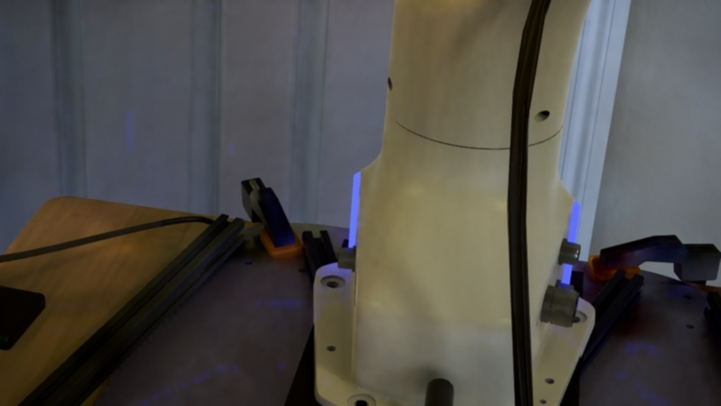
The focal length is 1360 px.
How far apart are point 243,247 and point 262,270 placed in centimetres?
3.6

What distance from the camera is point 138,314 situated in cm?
89.5

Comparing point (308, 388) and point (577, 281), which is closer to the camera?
point (308, 388)

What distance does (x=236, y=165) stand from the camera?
6.321 feet

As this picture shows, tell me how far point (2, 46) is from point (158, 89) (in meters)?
0.229

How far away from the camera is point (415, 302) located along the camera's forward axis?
781mm

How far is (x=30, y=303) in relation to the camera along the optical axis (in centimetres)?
92.6

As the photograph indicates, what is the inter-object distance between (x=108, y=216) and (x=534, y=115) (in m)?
0.402

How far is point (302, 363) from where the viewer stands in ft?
2.733

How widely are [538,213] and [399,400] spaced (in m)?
0.139

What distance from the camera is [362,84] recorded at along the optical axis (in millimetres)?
1834

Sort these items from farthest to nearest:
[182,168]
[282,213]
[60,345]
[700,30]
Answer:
1. [182,168]
2. [700,30]
3. [282,213]
4. [60,345]

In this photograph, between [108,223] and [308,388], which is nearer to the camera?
[308,388]

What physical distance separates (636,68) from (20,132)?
0.876 meters

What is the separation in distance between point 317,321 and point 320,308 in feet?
0.049

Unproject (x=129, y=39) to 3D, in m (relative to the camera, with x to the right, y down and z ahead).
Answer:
(-0.316, -0.224, 1.868)

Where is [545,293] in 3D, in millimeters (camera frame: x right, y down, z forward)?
(111, 54, 818)

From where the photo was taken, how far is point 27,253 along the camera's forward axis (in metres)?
0.871

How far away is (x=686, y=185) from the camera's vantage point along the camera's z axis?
5.941 feet

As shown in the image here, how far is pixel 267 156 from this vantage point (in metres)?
1.911

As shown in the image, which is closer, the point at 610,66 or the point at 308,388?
the point at 308,388

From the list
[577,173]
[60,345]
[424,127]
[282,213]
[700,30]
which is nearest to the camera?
[424,127]

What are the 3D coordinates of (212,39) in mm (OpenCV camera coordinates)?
(-201, -222, 1856)
